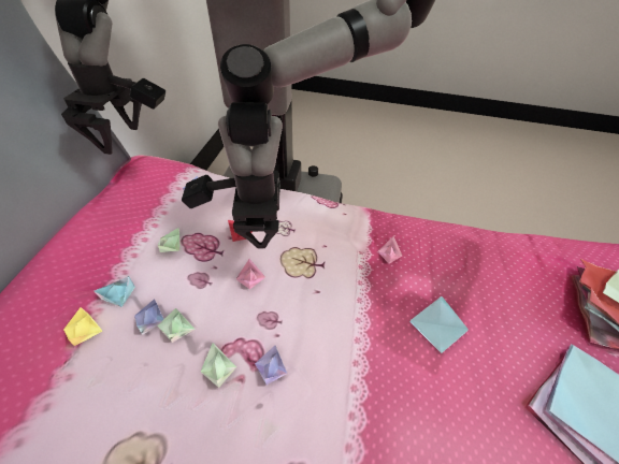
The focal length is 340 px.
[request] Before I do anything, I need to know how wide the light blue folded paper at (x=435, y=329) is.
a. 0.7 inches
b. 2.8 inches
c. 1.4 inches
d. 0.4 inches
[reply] b
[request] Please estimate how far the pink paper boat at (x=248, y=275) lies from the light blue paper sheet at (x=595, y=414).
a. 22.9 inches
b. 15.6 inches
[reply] a
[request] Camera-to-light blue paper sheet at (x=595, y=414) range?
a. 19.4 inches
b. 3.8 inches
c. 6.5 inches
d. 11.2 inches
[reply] a
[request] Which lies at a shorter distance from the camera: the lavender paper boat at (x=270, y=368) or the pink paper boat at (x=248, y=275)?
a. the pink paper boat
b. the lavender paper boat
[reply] b
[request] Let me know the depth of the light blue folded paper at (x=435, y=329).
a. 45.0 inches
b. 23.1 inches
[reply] b
